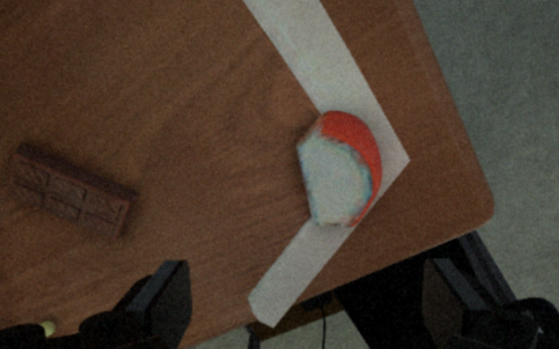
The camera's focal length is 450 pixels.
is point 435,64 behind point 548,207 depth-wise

No.

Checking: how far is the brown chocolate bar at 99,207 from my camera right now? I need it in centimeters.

25.6

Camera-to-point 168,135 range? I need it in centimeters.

24.9

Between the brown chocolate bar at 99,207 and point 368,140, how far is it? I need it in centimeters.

15.2

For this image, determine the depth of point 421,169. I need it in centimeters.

24.7

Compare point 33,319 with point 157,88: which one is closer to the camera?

point 157,88

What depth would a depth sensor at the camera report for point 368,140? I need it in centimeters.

22.3

